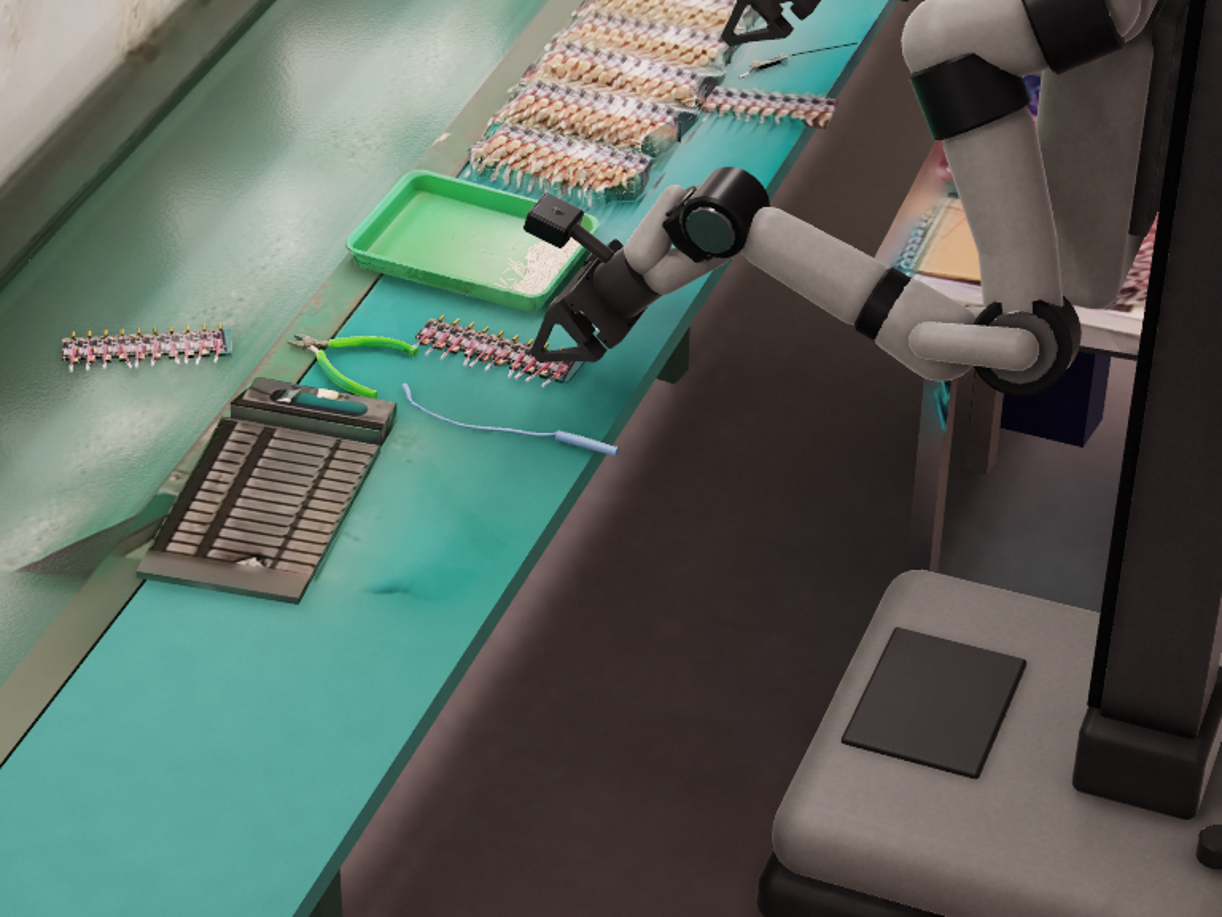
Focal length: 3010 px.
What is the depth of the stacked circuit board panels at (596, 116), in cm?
316.5
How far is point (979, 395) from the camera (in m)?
3.816
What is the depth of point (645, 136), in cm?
311.8
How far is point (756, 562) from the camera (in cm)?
374.9
